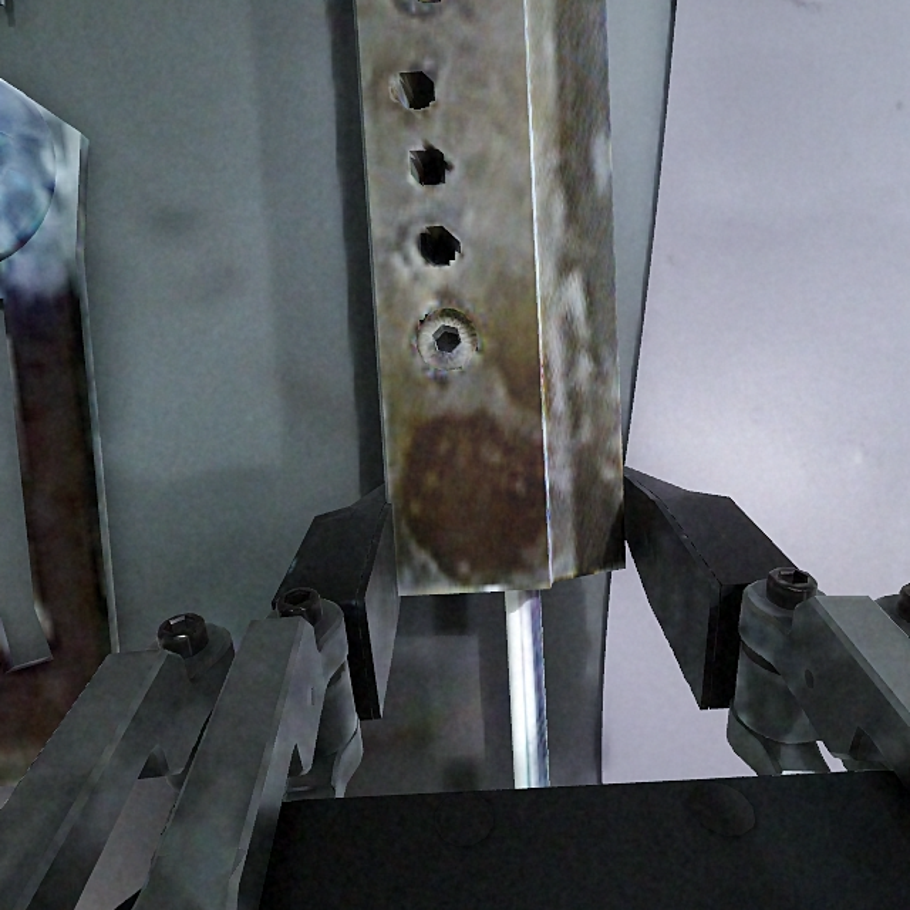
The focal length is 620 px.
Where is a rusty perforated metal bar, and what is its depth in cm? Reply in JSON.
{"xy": [499, 158], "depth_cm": 10.6}
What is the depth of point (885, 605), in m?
0.071
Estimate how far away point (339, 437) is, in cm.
15.2
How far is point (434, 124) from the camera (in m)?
0.106
